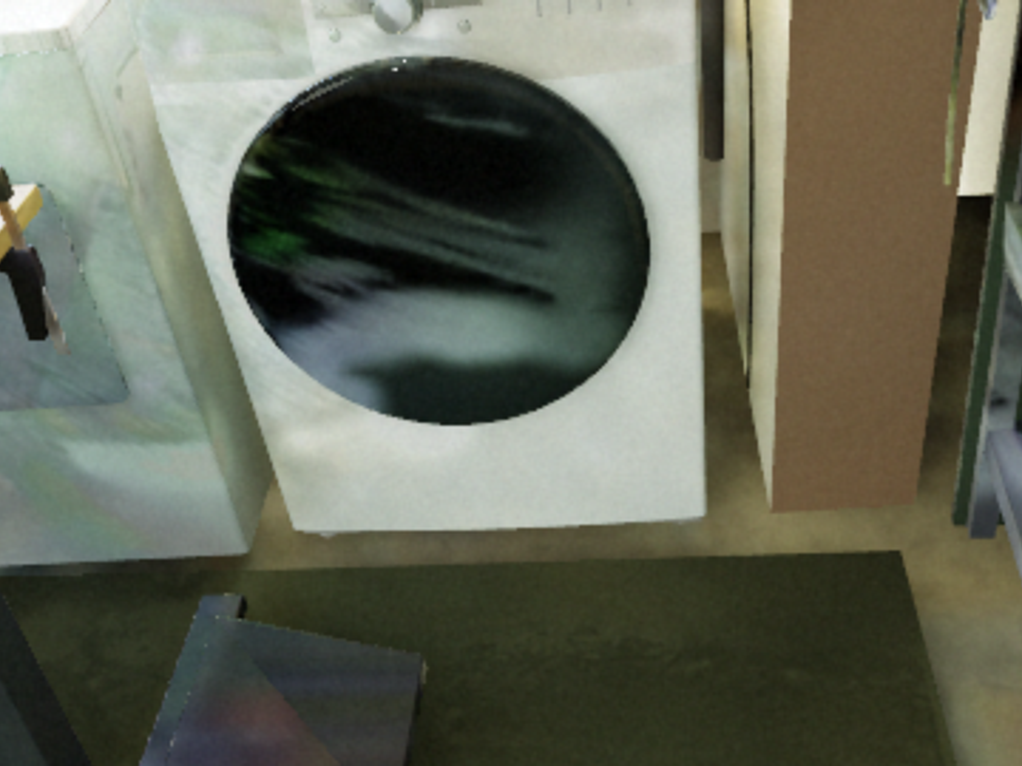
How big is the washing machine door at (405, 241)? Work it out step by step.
Real span ≈ 55.5 cm
Edge pixels: (227, 241), (649, 241)
Apparent span = 649 - 227 = 422 px
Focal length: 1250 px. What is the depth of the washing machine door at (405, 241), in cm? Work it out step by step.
Distance from the camera = focal length * real span / apparent span = 1250 * 55.5 / 422 = 164.4 cm
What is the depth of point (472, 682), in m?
1.856
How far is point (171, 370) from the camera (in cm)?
187.6
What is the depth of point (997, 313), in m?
1.722
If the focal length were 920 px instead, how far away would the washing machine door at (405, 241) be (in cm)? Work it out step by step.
Distance from the camera = focal length * real span / apparent span = 920 * 55.5 / 422 = 121.0 cm
